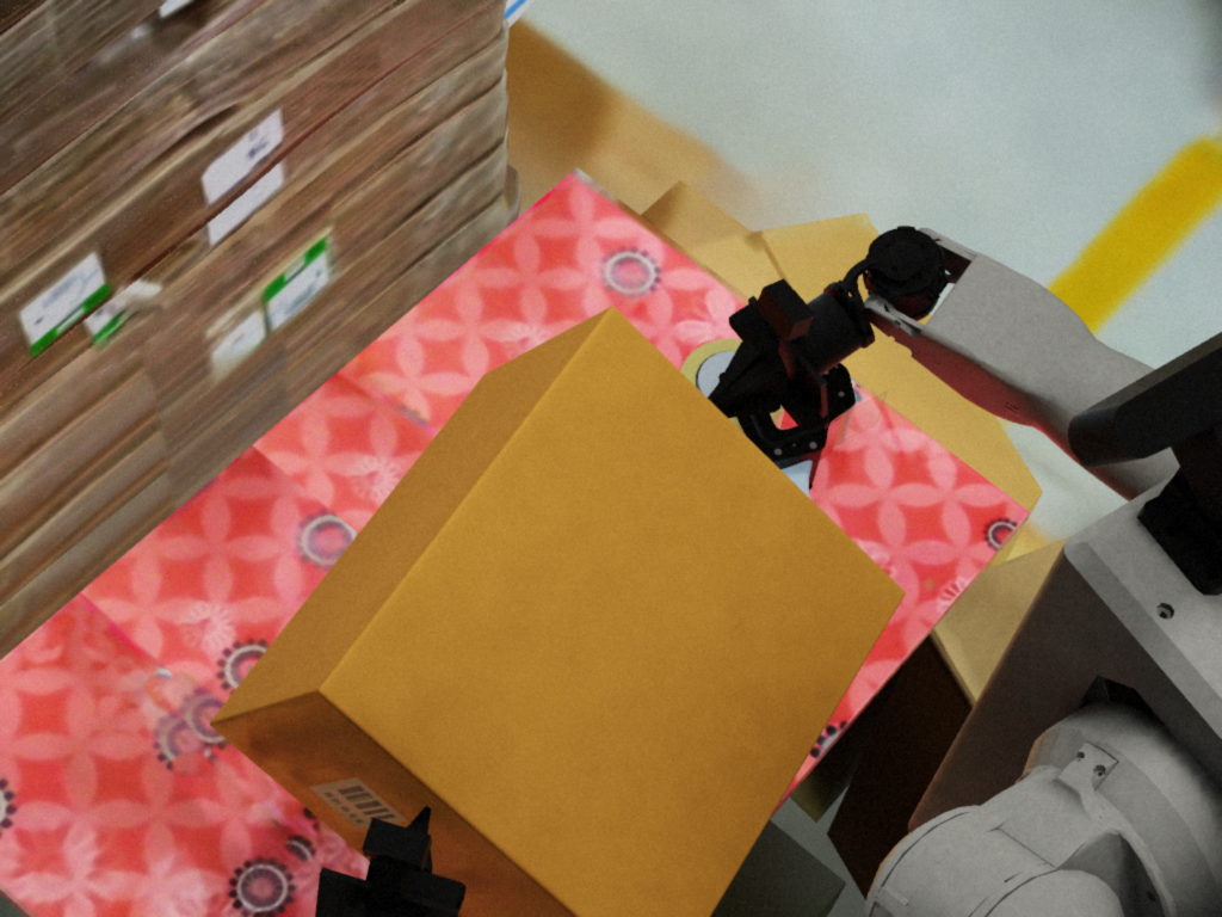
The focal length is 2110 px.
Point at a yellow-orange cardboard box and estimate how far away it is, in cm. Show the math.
Location: (653, 726)
Endpoints: (385, 500), (775, 808)
Apparent span = √((775 − 385)² + (808 − 500)²) = 497 px
Physical span ≈ 41.0 cm
Depth = focal length × physical span ÷ apparent span = 2110 × 41.0 ÷ 497 = 174.1 cm
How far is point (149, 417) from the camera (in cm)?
207.7
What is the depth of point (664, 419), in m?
1.717
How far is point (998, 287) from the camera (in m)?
1.764
